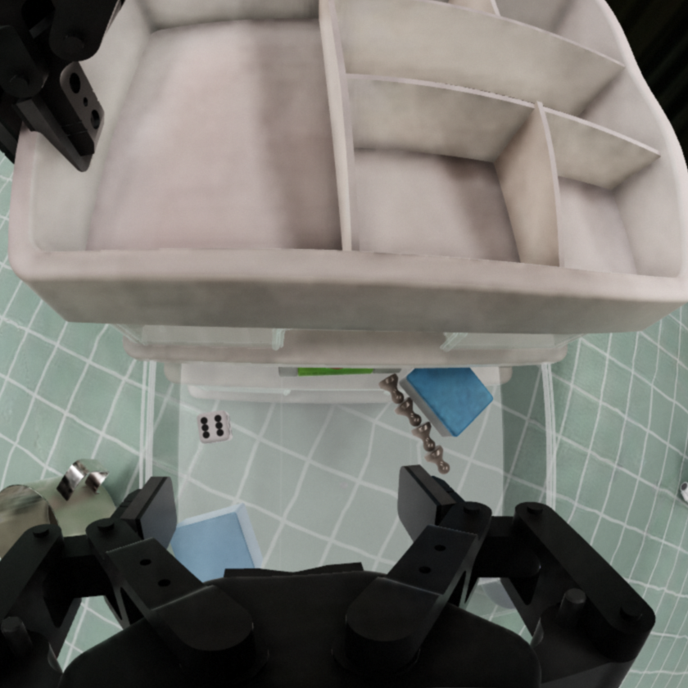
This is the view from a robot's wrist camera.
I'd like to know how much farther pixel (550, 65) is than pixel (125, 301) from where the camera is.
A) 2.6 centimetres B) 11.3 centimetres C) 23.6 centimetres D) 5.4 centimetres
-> A) 2.6 centimetres
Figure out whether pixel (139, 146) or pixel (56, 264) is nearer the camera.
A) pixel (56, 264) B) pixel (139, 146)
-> A) pixel (56, 264)
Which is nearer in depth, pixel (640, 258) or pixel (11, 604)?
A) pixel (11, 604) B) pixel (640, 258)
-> A) pixel (11, 604)
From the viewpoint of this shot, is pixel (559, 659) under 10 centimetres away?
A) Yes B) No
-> A) Yes
